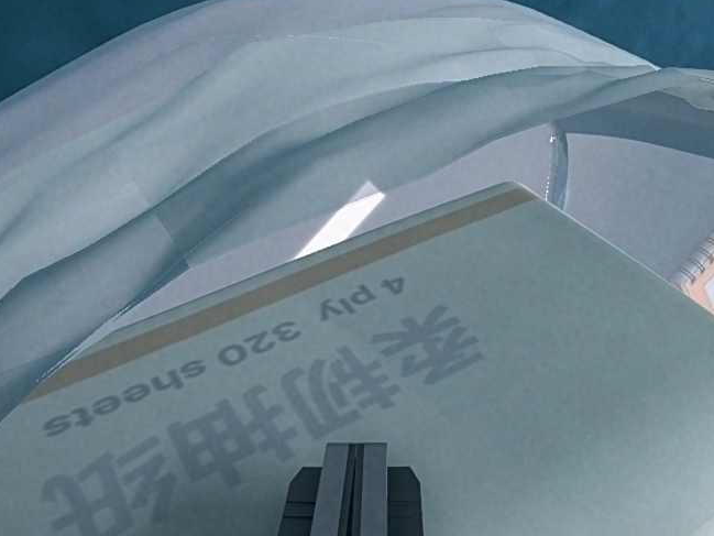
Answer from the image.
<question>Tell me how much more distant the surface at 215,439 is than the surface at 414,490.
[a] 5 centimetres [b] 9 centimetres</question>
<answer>[a]</answer>
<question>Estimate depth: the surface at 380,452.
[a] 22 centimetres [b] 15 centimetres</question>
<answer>[b]</answer>
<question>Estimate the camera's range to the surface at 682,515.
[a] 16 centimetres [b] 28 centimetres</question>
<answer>[a]</answer>
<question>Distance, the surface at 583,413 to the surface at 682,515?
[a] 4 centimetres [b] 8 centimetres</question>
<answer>[a]</answer>
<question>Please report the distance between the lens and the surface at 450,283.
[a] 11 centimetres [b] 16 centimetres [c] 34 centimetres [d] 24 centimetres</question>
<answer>[d]</answer>
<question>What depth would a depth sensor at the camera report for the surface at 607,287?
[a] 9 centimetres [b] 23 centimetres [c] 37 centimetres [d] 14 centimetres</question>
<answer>[b]</answer>
